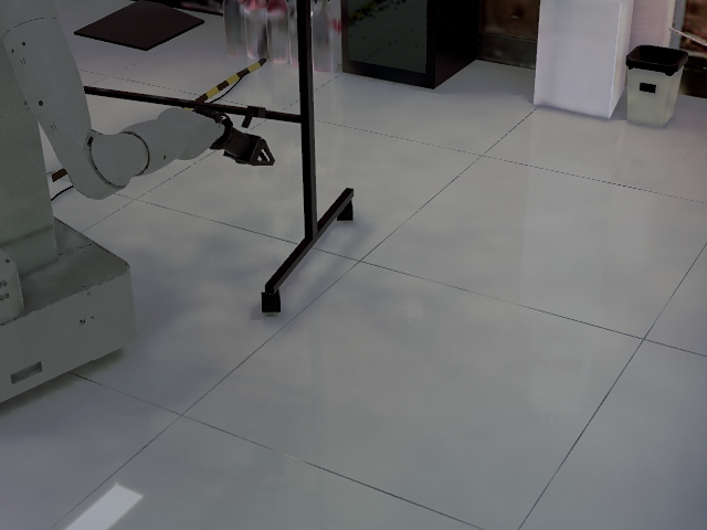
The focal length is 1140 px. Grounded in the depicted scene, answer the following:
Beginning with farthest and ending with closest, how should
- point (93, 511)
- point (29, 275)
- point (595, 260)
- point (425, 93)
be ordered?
point (425, 93) → point (595, 260) → point (29, 275) → point (93, 511)

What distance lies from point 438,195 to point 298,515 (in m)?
1.465

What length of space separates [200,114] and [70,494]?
0.875 meters

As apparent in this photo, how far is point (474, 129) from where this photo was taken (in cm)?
393.0

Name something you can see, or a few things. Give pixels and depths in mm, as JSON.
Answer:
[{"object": "whiteboard stand", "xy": [314, 233], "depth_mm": 3068}, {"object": "small trash bin", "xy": [646, 81], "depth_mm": 3853}]

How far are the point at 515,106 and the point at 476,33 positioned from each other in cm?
48.7

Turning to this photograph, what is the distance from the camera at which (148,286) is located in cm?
304.4

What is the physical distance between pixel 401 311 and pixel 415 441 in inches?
20.64

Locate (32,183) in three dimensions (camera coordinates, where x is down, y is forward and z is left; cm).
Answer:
(-18.2, 253.8, 72.0)

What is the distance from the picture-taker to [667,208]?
339.5 centimetres

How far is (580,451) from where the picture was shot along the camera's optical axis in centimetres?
242.4

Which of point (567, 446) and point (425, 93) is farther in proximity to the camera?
point (425, 93)

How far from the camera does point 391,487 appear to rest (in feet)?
7.647

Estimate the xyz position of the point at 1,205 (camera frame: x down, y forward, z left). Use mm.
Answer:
(-131, 2502, 779)

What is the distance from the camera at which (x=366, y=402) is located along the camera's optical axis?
2.583 meters

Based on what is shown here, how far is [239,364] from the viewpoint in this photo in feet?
8.917

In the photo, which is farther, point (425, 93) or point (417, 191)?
point (425, 93)

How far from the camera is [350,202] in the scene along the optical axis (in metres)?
3.317
